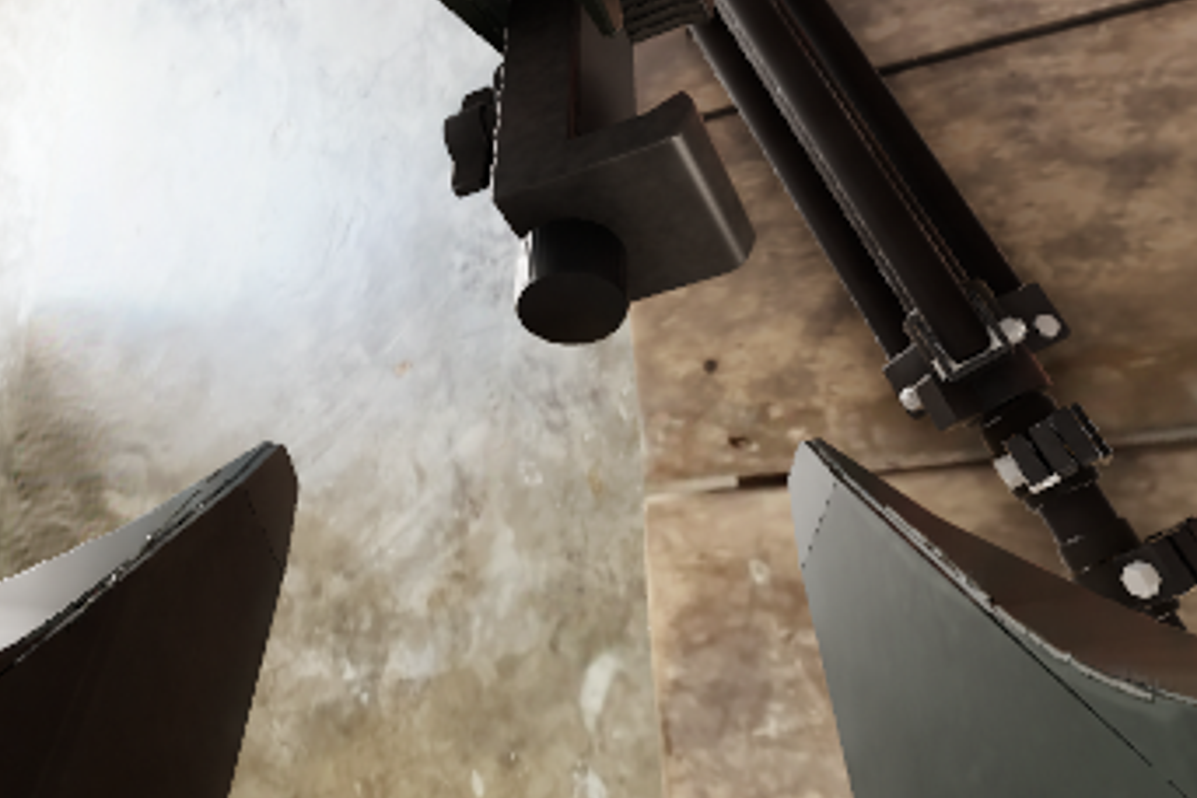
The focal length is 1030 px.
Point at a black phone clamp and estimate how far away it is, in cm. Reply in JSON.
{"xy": [586, 264], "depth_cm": 14.8}
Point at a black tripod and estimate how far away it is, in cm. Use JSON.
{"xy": [785, 89], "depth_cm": 34.9}
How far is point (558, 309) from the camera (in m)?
0.152
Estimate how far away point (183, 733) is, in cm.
11.1
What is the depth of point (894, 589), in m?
0.108
